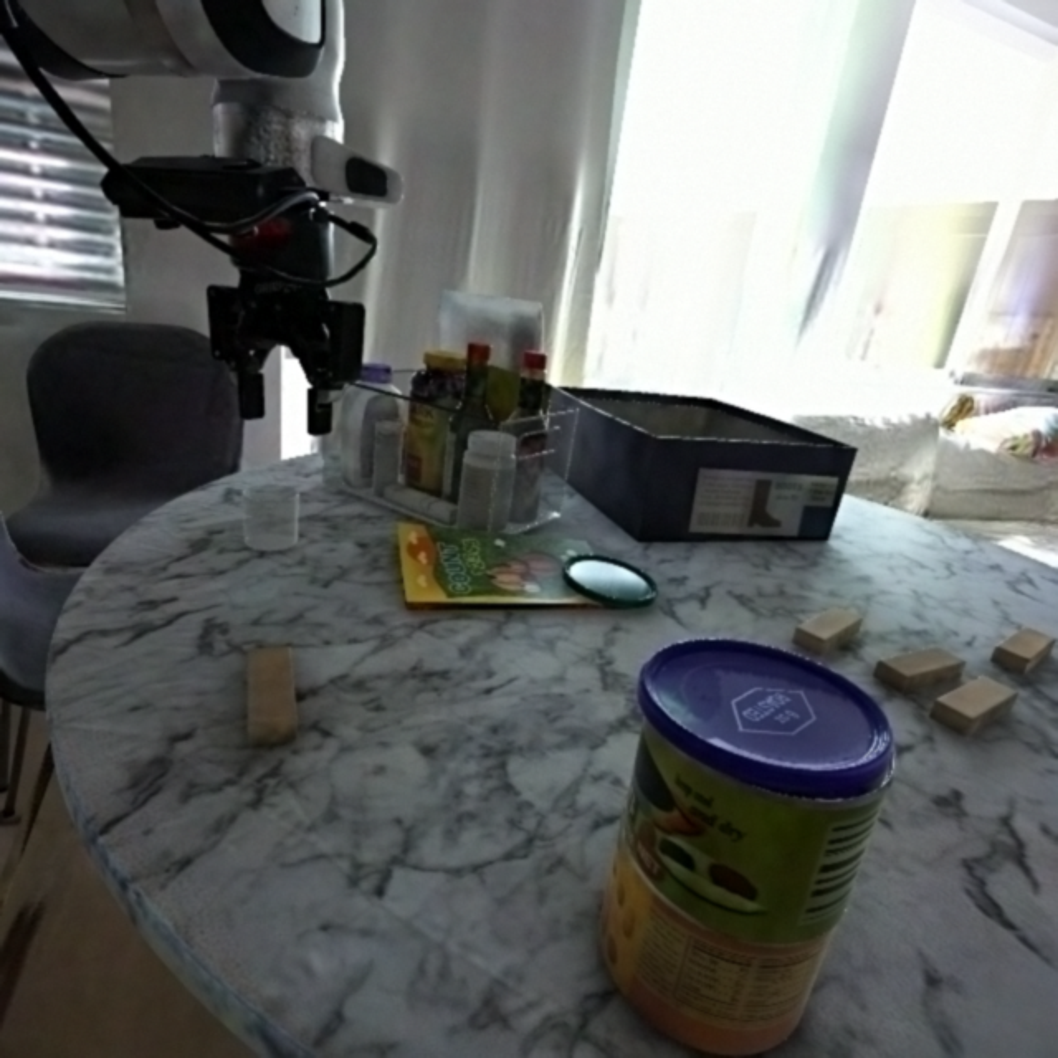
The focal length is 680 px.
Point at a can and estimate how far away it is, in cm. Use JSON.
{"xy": [719, 853], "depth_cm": 21.6}
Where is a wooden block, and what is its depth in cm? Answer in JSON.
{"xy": [974, 700], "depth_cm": 47.5}
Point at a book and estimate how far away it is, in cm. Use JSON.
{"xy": [433, 562], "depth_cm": 59.1}
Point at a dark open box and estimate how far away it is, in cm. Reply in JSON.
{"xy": [657, 438], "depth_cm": 69.5}
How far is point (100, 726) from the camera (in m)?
0.36
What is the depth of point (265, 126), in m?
0.45
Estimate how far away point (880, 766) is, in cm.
21.2
